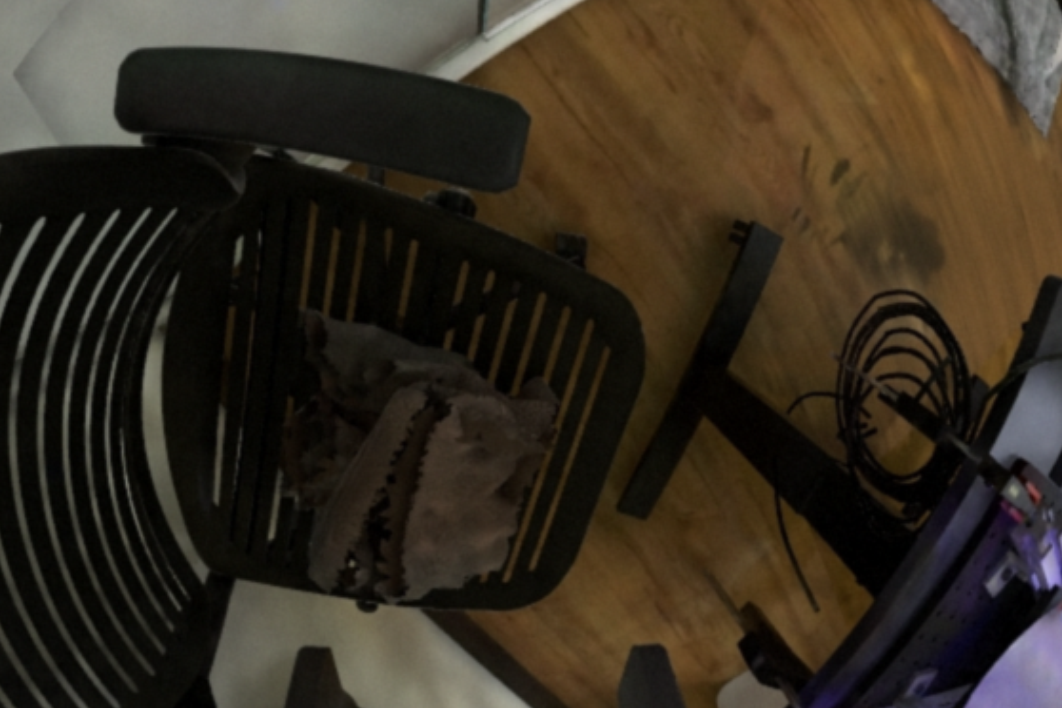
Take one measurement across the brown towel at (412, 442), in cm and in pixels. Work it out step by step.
Actual size: about 23.7 cm
Endpoints: (369, 597), (439, 348)
Apparent size = sqrt((439 - 369)^2 + (597 - 348)^2) = 259 px
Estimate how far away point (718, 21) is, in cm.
78.7
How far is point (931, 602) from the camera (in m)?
0.319
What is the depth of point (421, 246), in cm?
49.5
